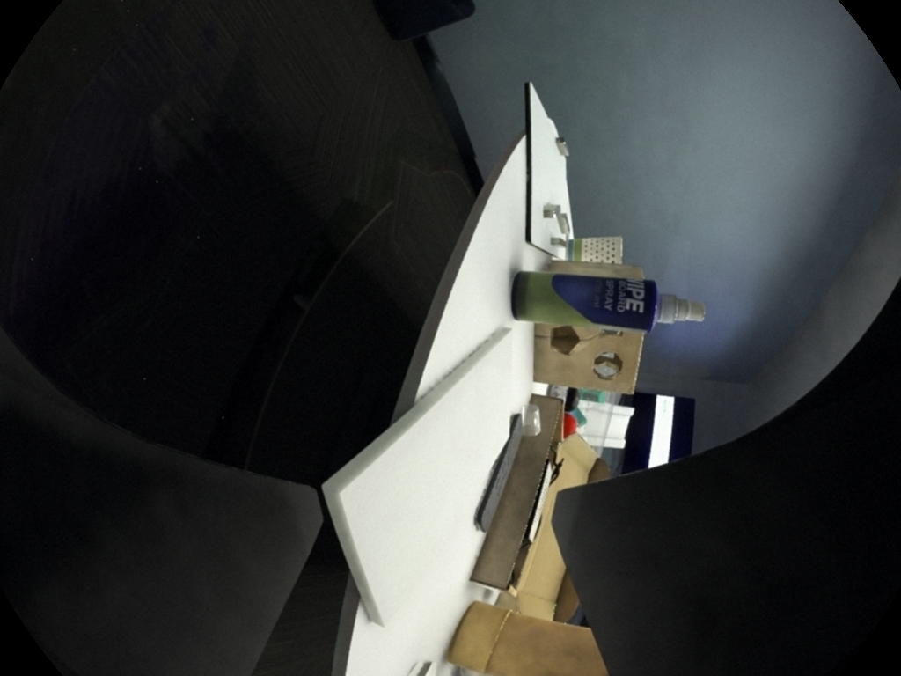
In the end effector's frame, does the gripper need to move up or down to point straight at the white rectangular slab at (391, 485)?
Down
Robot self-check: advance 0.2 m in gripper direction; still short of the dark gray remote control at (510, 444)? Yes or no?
Yes
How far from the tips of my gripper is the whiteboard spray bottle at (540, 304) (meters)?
0.263 m
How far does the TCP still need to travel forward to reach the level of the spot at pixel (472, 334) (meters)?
0.177 m
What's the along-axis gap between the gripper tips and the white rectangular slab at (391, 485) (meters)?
0.062 m
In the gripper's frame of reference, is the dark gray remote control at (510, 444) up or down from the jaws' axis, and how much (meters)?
Down by 0.143 m
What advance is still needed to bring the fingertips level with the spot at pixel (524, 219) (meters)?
0.313 m
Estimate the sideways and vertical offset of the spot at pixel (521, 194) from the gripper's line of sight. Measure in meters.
Right by 0.077 m; up by 0.120 m
